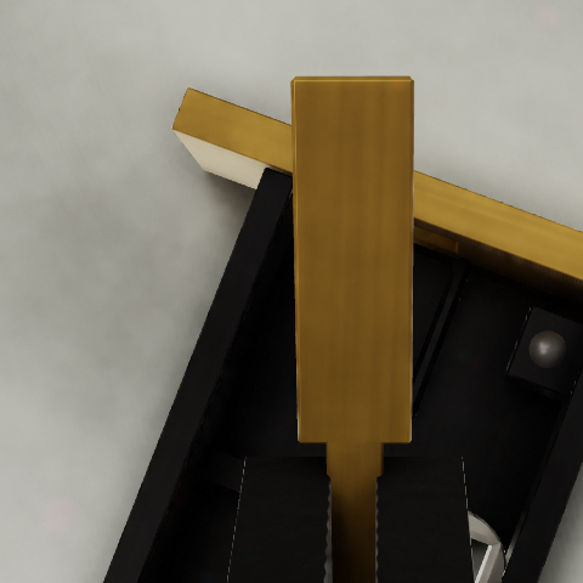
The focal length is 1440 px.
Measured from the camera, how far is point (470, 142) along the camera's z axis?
21.2 centimetres

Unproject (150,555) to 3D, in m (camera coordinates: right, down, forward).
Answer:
(-0.018, 0.034, 0.185)

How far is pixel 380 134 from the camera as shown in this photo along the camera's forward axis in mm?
117

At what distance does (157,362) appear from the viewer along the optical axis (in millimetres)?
211

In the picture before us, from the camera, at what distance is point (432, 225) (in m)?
0.184

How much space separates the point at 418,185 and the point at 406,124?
68 millimetres

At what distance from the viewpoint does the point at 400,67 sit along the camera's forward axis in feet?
0.704

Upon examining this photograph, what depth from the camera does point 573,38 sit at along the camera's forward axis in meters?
0.213

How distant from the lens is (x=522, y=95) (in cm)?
21.2

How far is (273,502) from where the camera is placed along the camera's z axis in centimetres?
12.3

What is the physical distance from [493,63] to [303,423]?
0.103m

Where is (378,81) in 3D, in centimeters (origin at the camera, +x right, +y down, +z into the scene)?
(0.7, -1.7, 11.6)

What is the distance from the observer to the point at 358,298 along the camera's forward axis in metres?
0.121

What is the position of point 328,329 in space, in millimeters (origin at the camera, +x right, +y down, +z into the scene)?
(3, 3, 122)
